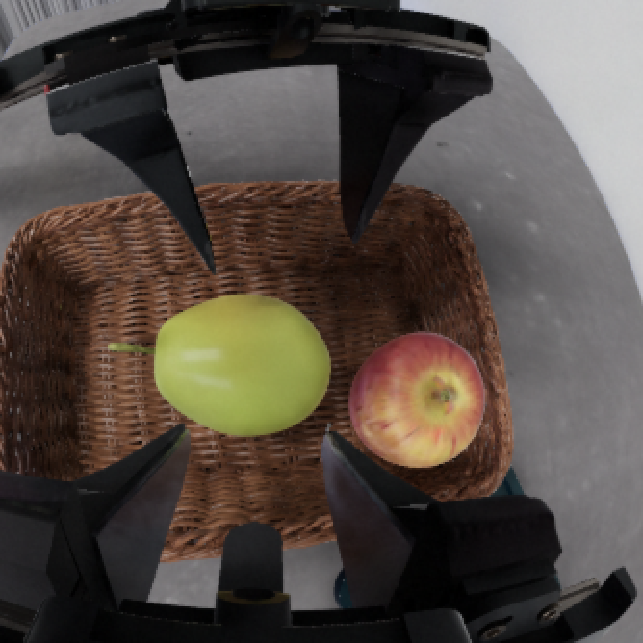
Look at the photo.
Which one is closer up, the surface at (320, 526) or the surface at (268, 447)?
the surface at (320, 526)
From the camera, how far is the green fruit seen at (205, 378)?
approx. 150 mm
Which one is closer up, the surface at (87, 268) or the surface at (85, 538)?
the surface at (85, 538)
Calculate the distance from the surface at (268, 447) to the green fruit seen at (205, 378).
approx. 84 mm
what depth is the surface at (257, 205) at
approx. 213 mm
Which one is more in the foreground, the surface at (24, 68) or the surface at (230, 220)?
the surface at (24, 68)
